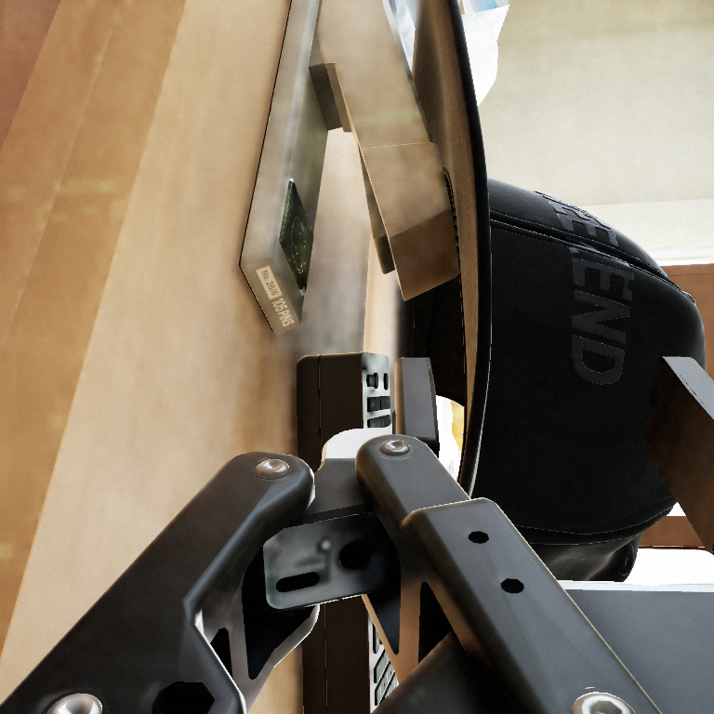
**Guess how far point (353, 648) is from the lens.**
268 mm

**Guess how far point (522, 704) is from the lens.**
72 mm

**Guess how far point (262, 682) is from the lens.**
113 mm

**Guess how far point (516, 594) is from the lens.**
84 mm

